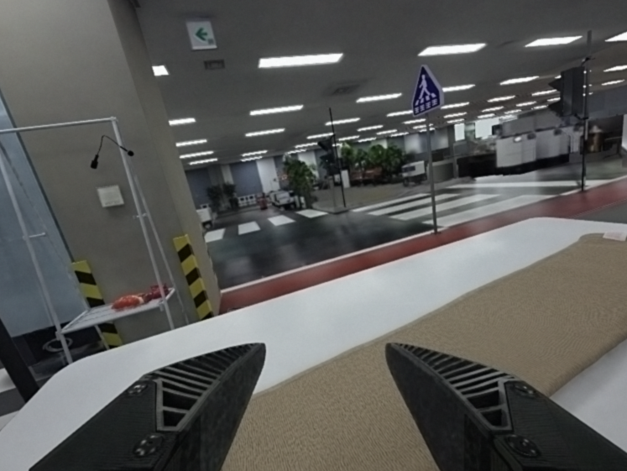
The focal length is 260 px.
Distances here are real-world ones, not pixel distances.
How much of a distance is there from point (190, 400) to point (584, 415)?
0.328 metres

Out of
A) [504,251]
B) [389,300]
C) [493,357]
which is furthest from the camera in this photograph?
[504,251]

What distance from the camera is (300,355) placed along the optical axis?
0.365 meters

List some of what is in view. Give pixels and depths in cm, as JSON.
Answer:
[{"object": "snack bag", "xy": [122, 300], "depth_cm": 157.9}, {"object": "rack", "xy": [99, 317], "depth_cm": 155.5}]

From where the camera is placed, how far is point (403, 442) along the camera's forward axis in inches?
8.55

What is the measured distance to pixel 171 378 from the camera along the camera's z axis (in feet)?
0.270

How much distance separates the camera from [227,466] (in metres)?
0.225

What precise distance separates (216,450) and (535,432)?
0.272ft

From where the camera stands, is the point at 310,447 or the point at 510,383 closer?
the point at 510,383

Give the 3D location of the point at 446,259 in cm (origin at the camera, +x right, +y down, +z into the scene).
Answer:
(30.8, 5.7, 59.1)

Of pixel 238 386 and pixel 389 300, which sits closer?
pixel 238 386

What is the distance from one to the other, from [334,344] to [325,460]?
16.3cm

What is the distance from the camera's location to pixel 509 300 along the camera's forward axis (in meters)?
0.383

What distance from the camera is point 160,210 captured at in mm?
1809

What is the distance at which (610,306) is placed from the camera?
0.324 meters

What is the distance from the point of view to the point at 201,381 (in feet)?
0.268

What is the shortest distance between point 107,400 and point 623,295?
2.329 ft

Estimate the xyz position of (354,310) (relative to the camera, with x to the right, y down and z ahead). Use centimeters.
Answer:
(7.3, 13.4, 45.4)
